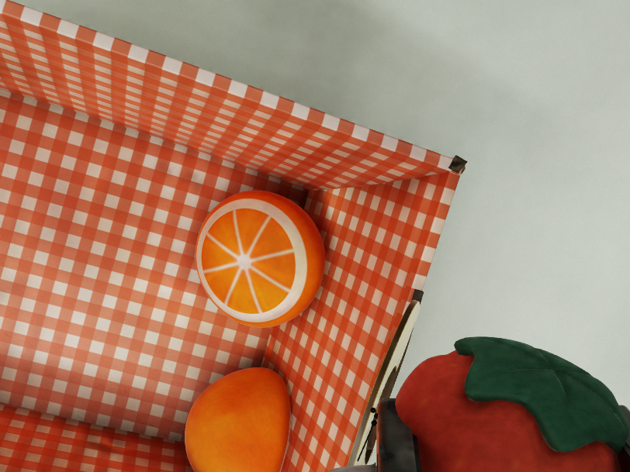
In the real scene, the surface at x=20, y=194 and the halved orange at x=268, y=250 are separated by 10.8 cm, point to point.
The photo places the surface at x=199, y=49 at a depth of 36.2 cm.
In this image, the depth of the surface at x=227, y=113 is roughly 26.1 cm.
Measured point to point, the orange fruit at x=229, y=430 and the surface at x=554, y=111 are 19.6 cm apart.
